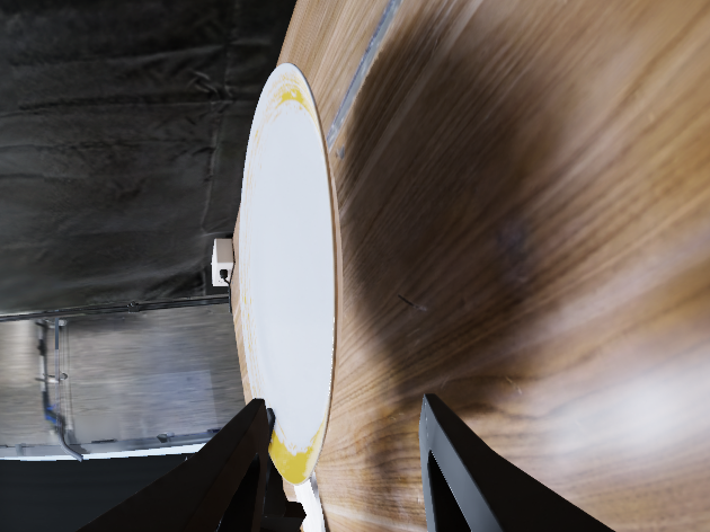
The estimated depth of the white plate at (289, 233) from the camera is 27.3 centimeters.
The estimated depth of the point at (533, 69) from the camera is 18.1 centimeters.
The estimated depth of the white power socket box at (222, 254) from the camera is 104.1 centimeters.
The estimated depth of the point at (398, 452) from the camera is 31.9 centimeters.
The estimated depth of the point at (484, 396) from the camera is 22.7 centimeters.
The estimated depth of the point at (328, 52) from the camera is 42.0 centimeters.
